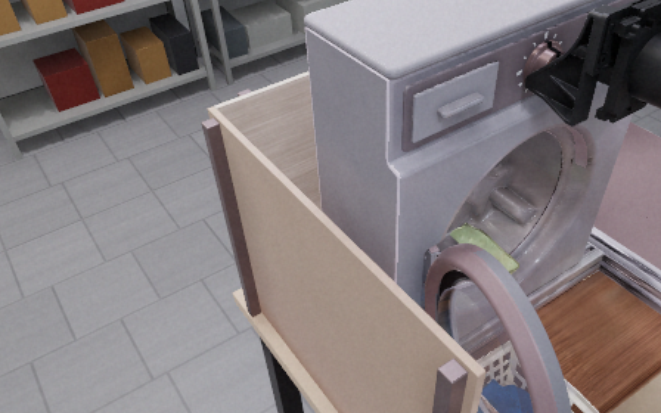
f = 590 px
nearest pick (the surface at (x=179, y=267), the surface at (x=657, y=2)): the surface at (x=657, y=2)
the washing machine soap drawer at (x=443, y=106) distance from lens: 0.54 m
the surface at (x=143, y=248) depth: 2.31 m
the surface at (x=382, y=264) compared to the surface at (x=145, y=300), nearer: the surface at (x=382, y=264)
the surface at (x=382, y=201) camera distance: 0.59 m
